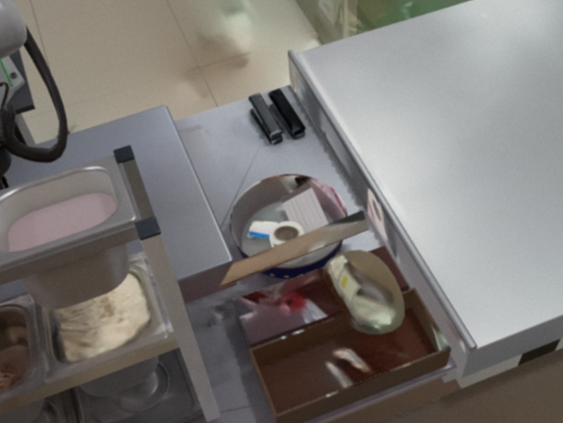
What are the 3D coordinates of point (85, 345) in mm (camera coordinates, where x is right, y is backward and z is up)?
(-253, -938, -173)

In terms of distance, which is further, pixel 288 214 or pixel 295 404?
pixel 288 214

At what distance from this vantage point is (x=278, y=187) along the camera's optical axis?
1.31 metres

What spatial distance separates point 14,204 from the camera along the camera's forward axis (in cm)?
85.6

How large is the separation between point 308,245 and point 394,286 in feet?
0.49

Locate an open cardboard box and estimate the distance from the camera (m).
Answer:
[296, 372], 1.116 m

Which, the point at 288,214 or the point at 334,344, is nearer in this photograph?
the point at 334,344

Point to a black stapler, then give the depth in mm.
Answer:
(281, 106), 1435 mm

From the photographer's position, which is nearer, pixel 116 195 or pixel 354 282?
pixel 116 195

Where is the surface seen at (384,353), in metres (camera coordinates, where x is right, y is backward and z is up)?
(0.160, -1.127, -0.221)

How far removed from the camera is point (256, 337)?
1098mm

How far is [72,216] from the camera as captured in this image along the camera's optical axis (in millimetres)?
843

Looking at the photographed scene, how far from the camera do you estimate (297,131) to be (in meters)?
1.41

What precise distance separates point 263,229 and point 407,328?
0.30 m

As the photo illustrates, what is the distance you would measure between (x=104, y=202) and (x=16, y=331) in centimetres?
29.5

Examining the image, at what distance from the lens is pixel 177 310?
0.83 meters

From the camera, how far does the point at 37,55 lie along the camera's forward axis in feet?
3.48

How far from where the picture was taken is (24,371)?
3.268 ft

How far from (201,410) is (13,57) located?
87.1cm
